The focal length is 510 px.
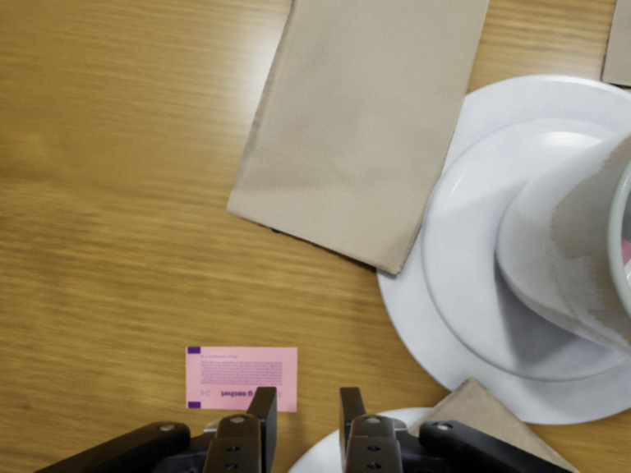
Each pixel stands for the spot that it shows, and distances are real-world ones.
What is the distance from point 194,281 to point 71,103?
0.397ft

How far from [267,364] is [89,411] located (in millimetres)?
102

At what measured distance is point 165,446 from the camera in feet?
0.425

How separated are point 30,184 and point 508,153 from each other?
26.1 centimetres

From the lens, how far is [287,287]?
11.02 inches

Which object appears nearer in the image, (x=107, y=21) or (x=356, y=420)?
(x=356, y=420)

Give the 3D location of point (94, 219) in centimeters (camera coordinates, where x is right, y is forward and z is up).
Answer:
(-12.3, 28.3, 0.9)

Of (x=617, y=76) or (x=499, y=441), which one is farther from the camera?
(x=617, y=76)

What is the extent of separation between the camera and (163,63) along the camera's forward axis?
285mm

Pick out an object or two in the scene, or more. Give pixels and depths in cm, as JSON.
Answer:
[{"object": "pink packet", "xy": [207, 374], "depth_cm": 27.7}, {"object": "brown napkin", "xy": [406, 65], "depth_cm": 27.9}]

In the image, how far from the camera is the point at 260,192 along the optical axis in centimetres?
27.9

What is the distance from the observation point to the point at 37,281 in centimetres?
28.3

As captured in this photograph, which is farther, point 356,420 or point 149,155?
point 149,155

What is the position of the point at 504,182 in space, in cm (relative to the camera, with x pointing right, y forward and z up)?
(9.9, 26.7, 2.8)

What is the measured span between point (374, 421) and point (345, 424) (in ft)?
0.041

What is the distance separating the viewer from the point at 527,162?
267 mm

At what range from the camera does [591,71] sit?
0.279 metres

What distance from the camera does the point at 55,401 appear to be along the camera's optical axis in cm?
28.1
